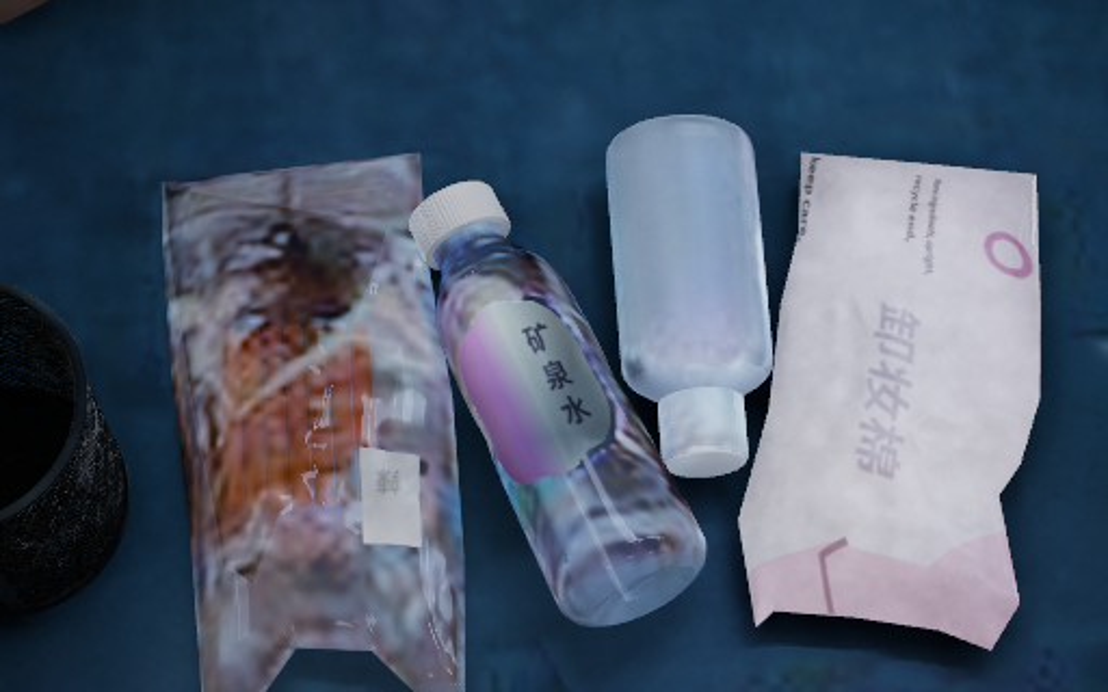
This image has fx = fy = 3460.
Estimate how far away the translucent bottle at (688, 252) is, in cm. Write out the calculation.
Actual size ≈ 9.8 cm
Endpoints: (678, 114), (698, 386)
Size in the image = sqrt((698 - 678)^2 + (386 - 114)^2) = 273 px
Distance = focal length * actual size / size in the image = 3460 * 9.8 / 273 = 124.2 cm
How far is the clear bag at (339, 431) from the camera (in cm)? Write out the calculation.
Actual size ≈ 9.6 cm
Endpoints: (179, 447), (453, 420)
Size in the image = sqrt((453 - 179)^2 + (447 - 420)^2) = 275 px
Distance = focal length * actual size / size in the image = 3460 * 9.6 / 275 = 120.8 cm
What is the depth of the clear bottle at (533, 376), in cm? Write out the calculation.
Actual size ≈ 14.7 cm
Endpoints: (460, 229), (651, 611)
Size in the image = sqrt((651 - 460)^2 + (611 - 229)^2) = 427 px
Distance = focal length * actual size / size in the image = 3460 * 14.7 / 427 = 119.1 cm
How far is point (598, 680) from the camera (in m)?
1.17
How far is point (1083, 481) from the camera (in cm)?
118.3
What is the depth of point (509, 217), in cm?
123.3
